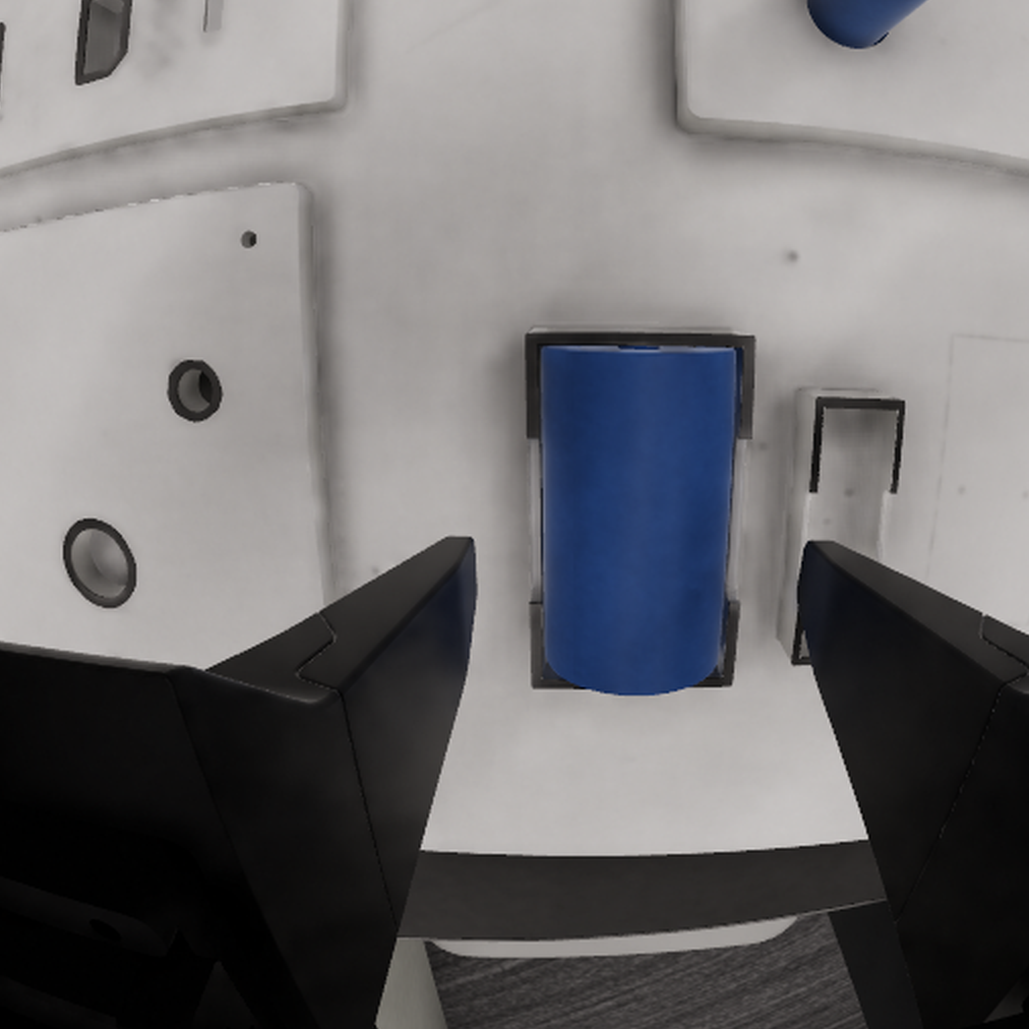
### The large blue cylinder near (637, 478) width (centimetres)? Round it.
3

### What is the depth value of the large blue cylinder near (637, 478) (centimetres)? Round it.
11

